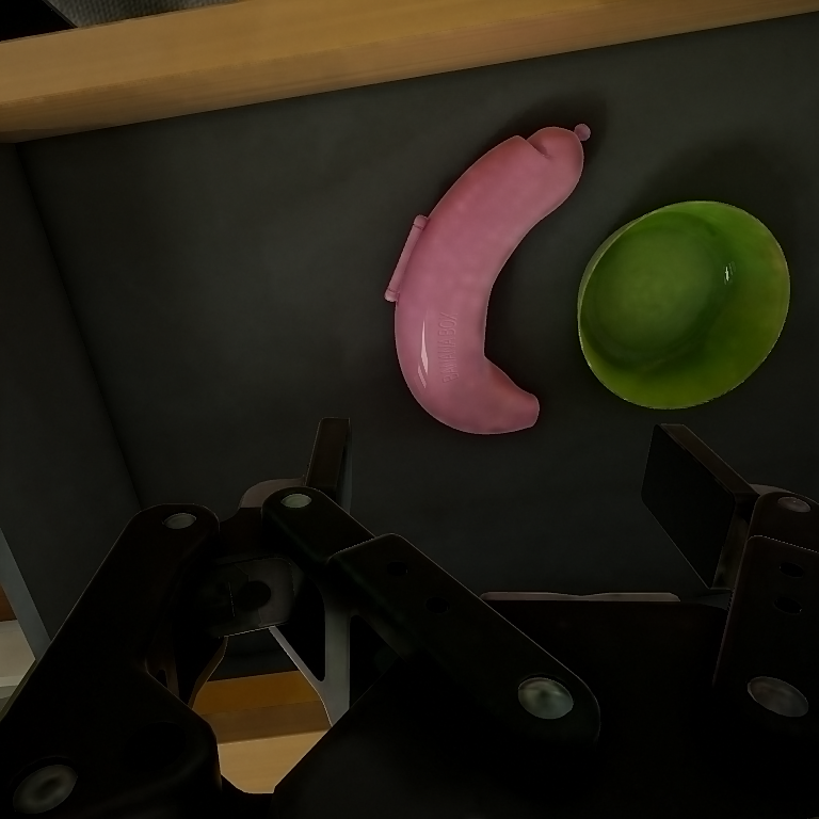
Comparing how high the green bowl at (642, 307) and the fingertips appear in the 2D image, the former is higher.
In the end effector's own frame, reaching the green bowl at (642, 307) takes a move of 138 mm right, 28 mm down and 254 mm forward.
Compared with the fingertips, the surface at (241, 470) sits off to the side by 128 mm left.
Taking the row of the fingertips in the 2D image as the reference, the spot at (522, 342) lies above it.
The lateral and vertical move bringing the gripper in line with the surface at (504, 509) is 58 mm right and 175 mm down.
